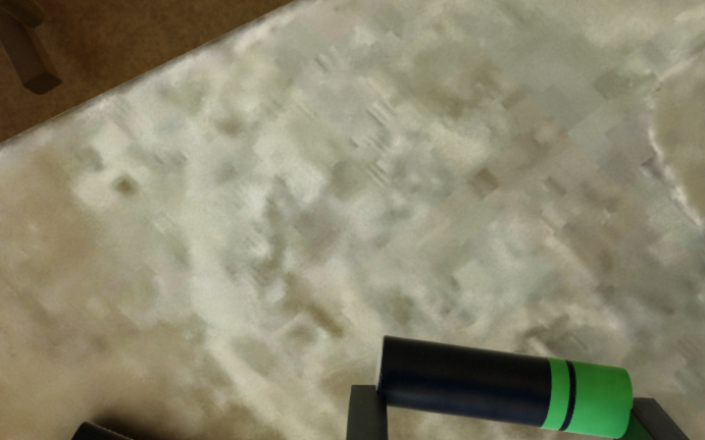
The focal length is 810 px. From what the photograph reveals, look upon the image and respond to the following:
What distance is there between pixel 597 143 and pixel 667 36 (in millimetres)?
28

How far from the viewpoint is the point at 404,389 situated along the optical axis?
0.155 metres

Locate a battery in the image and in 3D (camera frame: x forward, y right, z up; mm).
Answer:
[572,407], at (155, 42, -36)

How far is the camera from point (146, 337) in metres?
0.193

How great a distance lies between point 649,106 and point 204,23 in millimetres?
612

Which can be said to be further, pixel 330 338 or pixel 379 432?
pixel 330 338

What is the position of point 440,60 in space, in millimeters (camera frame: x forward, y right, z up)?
(183, 20, 36)

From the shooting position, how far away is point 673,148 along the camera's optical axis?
7.33 inches

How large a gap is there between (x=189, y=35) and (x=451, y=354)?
2.099ft

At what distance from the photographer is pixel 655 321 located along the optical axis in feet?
0.633

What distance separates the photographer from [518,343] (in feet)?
0.635

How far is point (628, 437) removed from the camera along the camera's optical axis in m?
0.155

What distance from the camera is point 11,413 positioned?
0.643ft

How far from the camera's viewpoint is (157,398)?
0.195 metres

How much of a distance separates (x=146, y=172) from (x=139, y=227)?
0.043ft

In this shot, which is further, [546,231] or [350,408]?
[546,231]

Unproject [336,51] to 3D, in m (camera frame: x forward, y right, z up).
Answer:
(0.182, -0.004, 0.038)
